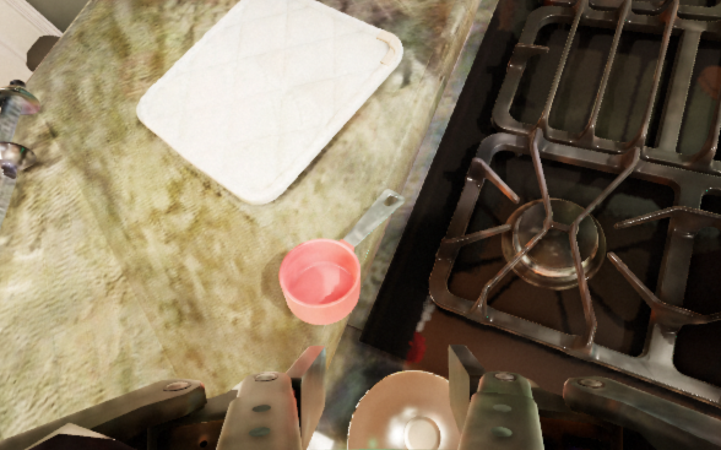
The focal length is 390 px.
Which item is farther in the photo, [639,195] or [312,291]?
[639,195]

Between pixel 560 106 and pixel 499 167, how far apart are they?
0.117 metres

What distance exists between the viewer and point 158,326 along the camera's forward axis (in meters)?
0.320

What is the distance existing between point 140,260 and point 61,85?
276mm

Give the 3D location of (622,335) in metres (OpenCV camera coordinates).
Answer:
(0.265, 0.112, 0.368)

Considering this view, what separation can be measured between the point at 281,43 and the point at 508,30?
349mm

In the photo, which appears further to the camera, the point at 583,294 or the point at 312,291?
the point at 583,294

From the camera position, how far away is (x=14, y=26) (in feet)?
4.615

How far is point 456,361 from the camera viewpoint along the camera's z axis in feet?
0.385

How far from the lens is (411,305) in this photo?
0.439 m

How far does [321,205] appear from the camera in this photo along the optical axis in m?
0.324

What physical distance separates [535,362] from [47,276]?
1.543ft

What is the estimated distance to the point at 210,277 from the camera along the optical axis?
32.5cm

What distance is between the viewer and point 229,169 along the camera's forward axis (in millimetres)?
350

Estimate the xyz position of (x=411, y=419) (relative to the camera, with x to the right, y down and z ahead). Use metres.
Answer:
(0.054, 0.203, 0.391)

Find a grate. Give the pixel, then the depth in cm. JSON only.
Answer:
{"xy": [662, 345], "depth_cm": 33.4}

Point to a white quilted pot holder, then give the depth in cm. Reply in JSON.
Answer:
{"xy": [276, 123], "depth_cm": 35.9}

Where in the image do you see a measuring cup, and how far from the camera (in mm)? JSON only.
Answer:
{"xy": [330, 274], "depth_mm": 291}

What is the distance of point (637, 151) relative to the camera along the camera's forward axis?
15.14 inches

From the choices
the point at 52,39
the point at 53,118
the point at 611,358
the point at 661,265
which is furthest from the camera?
the point at 52,39
